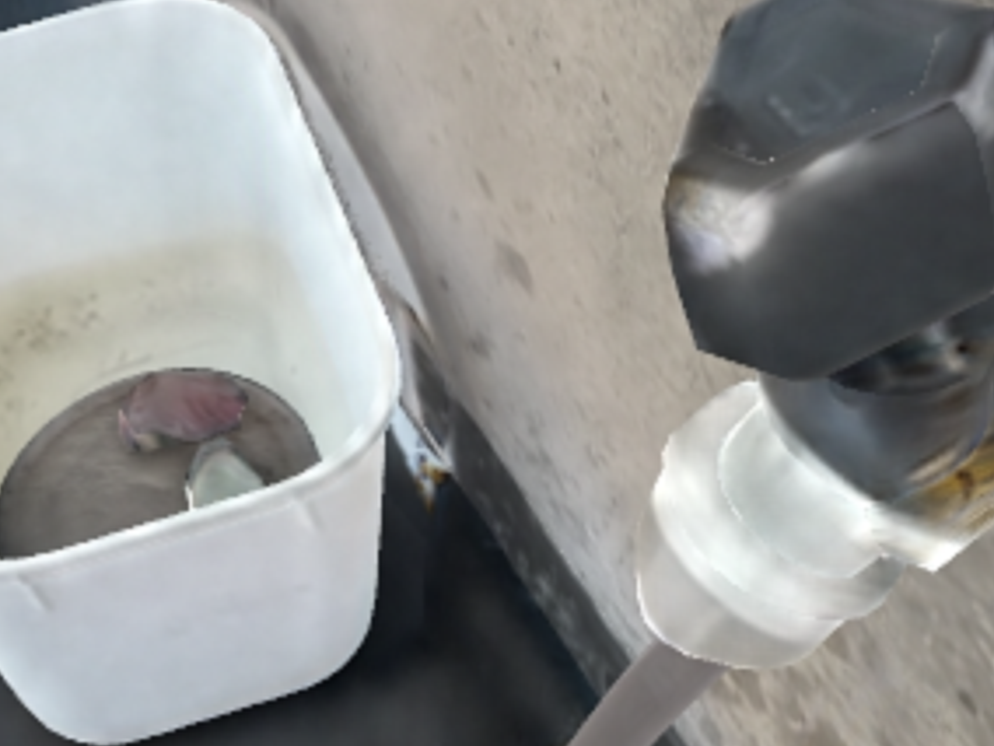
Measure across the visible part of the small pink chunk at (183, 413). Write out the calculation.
Physical size: about 3.4 cm
Endpoints: (119, 413), (237, 413)
Apparent size = 237 - 119 = 118 px
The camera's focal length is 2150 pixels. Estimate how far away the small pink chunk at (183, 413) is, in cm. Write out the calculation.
Depth = focal length * physical size / apparent size = 2150 * 3.4 / 118 = 61.9 cm
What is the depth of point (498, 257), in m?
0.48
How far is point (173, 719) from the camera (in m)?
0.56
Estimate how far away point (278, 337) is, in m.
0.65
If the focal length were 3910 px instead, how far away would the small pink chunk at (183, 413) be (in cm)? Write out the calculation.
Depth = focal length * physical size / apparent size = 3910 * 3.4 / 118 = 112.7 cm
